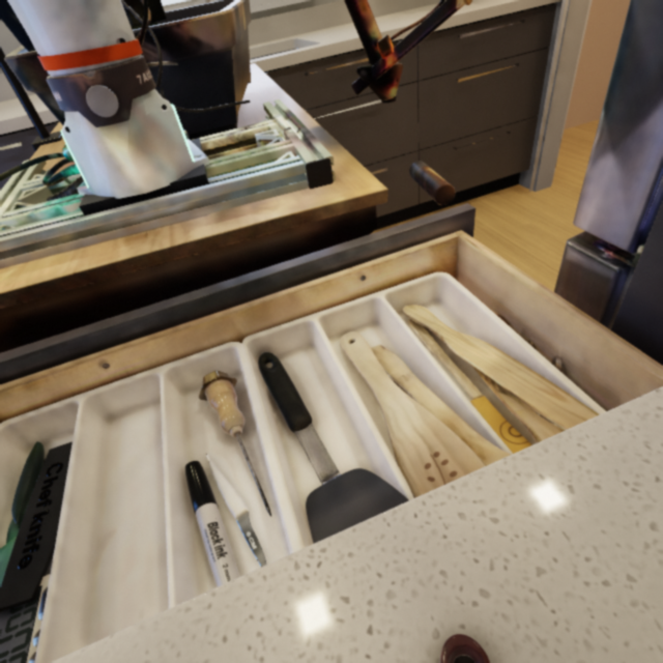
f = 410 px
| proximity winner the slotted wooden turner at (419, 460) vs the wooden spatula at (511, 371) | the slotted wooden turner |
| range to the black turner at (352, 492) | 35 centimeters |
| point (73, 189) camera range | 64 centimeters |
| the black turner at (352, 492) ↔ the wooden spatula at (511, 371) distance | 20 centimeters |
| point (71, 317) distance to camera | 54 centimeters |
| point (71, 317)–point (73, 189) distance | 24 centimeters |
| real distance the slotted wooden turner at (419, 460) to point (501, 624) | 18 centimeters |
